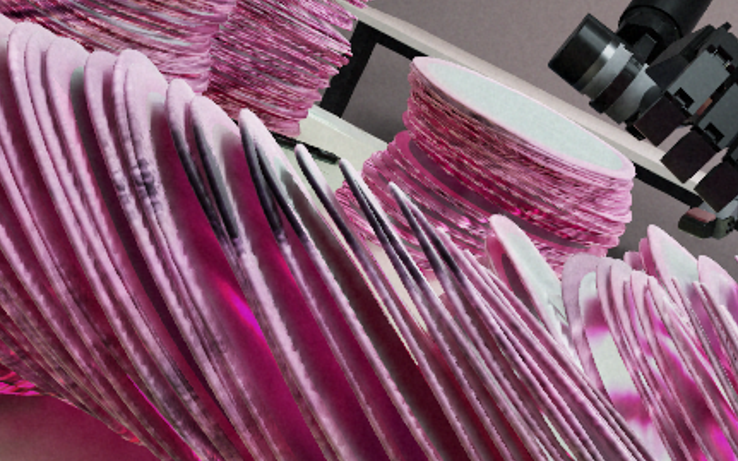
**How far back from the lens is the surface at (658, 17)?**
Depth: 149.5 cm.

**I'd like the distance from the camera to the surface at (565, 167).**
82.7 cm from the camera.

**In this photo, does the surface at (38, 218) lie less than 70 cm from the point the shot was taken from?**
Yes

